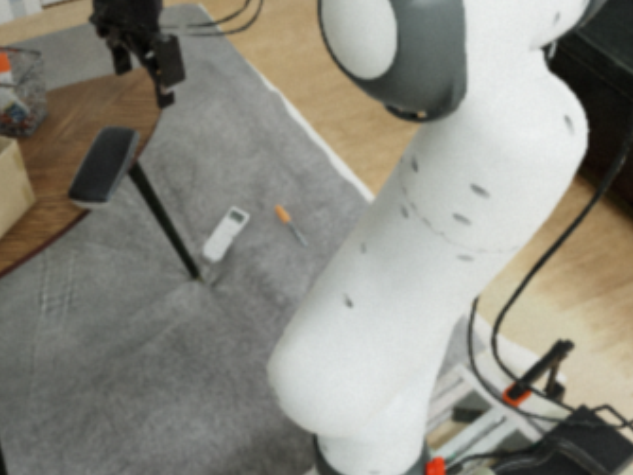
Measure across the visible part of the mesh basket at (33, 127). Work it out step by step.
Actual span ≈ 13.5 cm
Opposite edges: (2, 45), (8, 134)
Apparent span = √((8 - 2)² + (134 - 45)²) = 89 px
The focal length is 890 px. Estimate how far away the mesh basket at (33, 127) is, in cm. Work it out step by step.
Depth = focal length · actual span / apparent span = 890 · 13.5 / 89 = 135.0 cm
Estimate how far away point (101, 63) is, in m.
2.290
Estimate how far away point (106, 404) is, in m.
1.501
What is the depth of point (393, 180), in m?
0.654
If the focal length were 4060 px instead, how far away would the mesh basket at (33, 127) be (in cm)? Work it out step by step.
Depth = focal length · actual span / apparent span = 4060 · 13.5 / 89 = 615.8 cm
